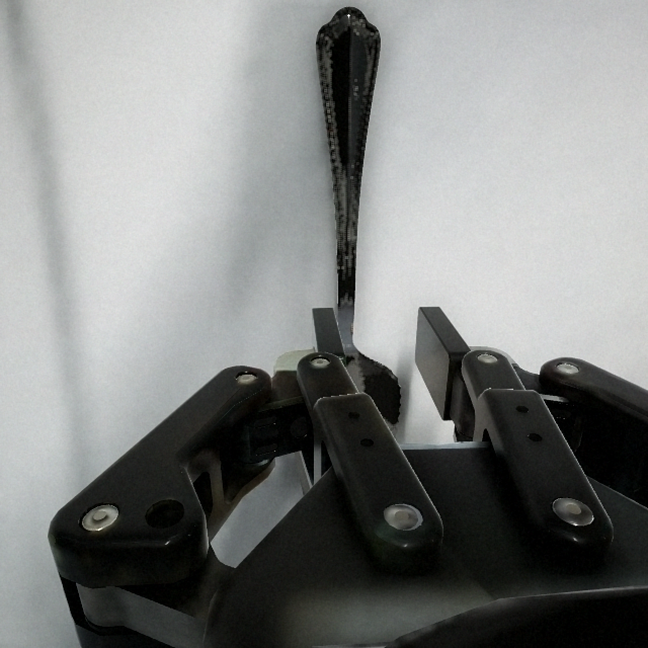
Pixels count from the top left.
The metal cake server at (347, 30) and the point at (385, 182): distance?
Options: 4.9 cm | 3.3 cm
4.9 cm
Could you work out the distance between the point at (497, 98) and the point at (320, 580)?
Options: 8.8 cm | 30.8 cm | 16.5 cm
16.5 cm
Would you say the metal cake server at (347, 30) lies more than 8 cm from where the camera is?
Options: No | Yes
Yes
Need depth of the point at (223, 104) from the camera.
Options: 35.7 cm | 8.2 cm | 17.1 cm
17.1 cm
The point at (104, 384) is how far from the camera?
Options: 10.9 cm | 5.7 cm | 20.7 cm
20.7 cm
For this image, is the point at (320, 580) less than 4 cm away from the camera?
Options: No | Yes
No
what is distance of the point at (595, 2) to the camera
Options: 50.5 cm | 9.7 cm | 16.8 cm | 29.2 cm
16.8 cm
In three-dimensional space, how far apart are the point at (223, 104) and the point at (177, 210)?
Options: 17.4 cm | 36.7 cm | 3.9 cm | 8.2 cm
3.9 cm
